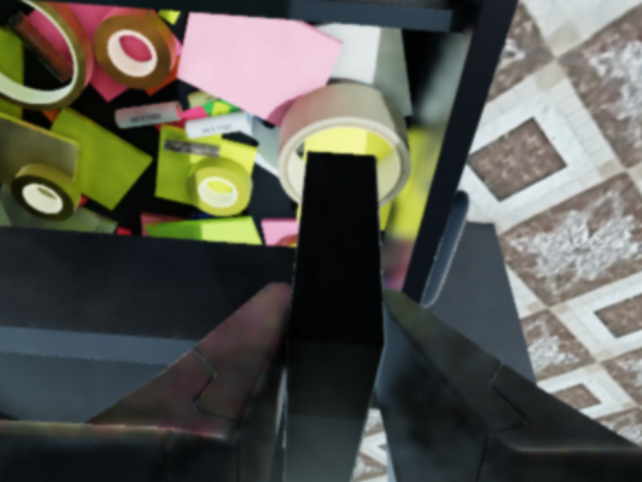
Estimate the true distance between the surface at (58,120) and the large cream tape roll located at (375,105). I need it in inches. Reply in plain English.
Somewhere around 9.7 inches.
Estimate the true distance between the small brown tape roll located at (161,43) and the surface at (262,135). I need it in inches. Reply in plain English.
Somewhere around 4.1 inches.
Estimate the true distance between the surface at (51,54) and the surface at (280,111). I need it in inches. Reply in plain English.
Somewhere around 6.5 inches.
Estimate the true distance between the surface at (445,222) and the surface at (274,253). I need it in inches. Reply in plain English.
Somewhere around 8.6 inches.
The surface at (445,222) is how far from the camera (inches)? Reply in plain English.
13.4 inches or so.
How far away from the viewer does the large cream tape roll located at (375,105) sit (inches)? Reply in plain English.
Its depth is about 13.9 inches.
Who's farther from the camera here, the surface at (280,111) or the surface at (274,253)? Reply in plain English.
It's the surface at (280,111).
